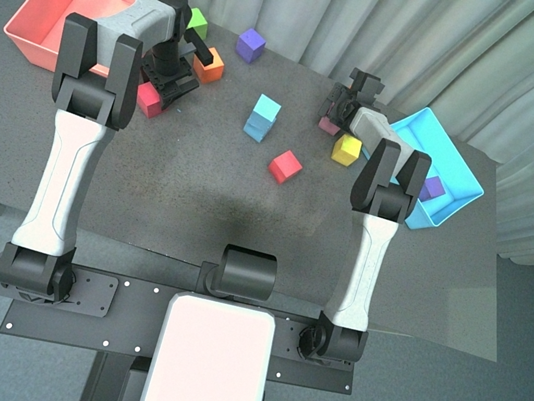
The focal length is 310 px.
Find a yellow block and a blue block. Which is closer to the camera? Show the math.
Yellow block: pixel (342, 149), depth: about 90.2 cm
Blue block: pixel (264, 103), depth: about 80.0 cm
Comparison: 80.0 < 90.2
Answer: blue block
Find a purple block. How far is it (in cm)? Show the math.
Position in the image: (246, 47)
Endpoints: (239, 35), (260, 56)
Size in pixels = sqrt((260 - 239)^2 + (56 - 35)^2) = 30 px
Physical size: about 9.3 cm
Depth = focal length * physical size / size in pixels = 310 * 9.3 / 30 = 96.1 cm
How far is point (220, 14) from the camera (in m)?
0.960
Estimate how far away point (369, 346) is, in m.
1.617
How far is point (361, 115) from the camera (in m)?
0.655
